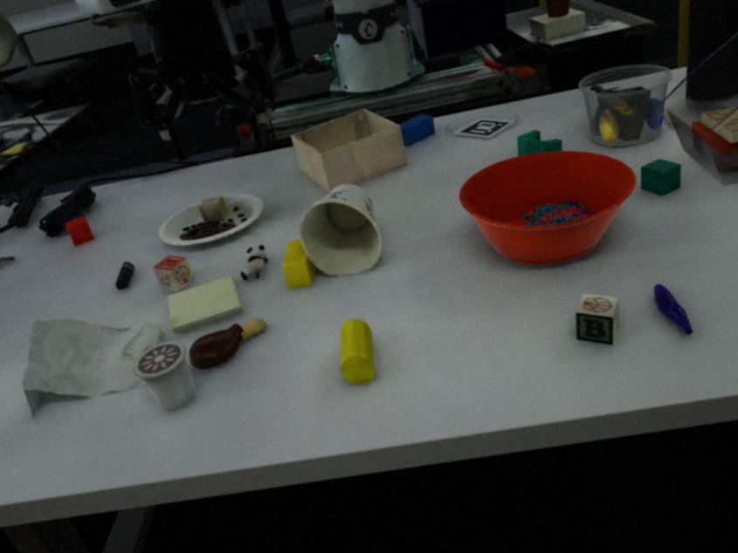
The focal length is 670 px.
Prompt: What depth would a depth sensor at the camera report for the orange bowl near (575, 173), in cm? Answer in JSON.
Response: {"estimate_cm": 75.5}

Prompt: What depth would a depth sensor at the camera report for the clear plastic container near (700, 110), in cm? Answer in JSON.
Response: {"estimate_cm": 75.5}

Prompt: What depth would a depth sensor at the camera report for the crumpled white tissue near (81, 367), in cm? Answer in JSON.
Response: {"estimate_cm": 68.1}

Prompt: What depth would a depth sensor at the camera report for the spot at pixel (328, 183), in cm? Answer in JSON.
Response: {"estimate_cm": 95.5}

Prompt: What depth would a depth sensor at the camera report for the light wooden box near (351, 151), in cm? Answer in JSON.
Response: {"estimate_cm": 95.0}

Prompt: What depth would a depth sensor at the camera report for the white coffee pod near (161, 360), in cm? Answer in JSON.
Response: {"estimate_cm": 59.3}

